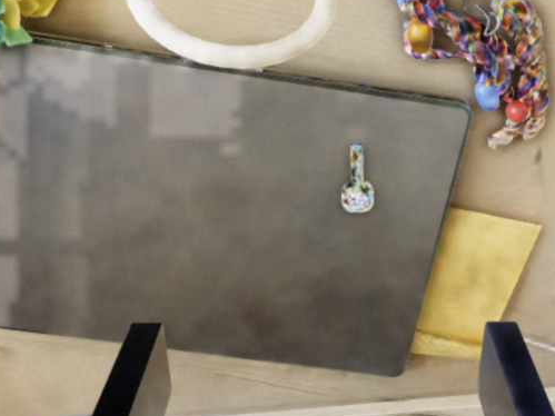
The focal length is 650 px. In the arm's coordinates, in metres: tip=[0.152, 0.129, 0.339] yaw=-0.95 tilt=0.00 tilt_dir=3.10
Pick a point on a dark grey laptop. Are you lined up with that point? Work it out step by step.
Dark grey laptop: at (109, 142)
Going straight down, the gripper lands at: (326, 36)
Error right in the picture ~ -0.154 m
Error up in the picture ~ -0.072 m
Picture right, in the arm's axes = (cos(yaw), sin(yaw)) = (cos(-0.95), sin(-0.95)) = (0.582, -0.813)
Picture up, in the arm's axes = (-sin(yaw), cos(yaw)) = (0.813, 0.582)
Move = error right * picture right + error up * picture up = -0.154 * (0.582, -0.813) + (-0.072) * (0.813, 0.582) = (-0.148, 0.083) m
New position = tip + move = (0.152, 0.129) + (-0.148, 0.083) = (0.004, 0.212) m
Distance to move = sqrt((-0.148)**2 + 0.083**2) = 0.170 m
Lined up (within 0.02 m)? 0.170 >= 0.02, so no
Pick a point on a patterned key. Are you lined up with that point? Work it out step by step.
Patterned key: at (353, 197)
Going straight down, the gripper lands at: (326, 36)
Error right in the picture ~ 0.020 m
Error up in the picture ~ -0.113 m
Picture right, in the arm's axes = (cos(yaw), sin(yaw)) = (cos(-0.95), sin(-0.95)) = (0.582, -0.813)
Picture up, in the arm's axes = (-sin(yaw), cos(yaw)) = (0.813, 0.582)
Move = error right * picture right + error up * picture up = 0.020 * (0.582, -0.813) + (-0.113) * (0.813, 0.582) = (-0.080, -0.082) m
New position = tip + move = (0.152, 0.129) + (-0.080, -0.082) = (0.072, 0.047) m
Distance to move = sqrt((-0.080)**2 + (-0.082)**2) = 0.115 m
Lined up (within 0.02 m)? 0.115 >= 0.02, so no
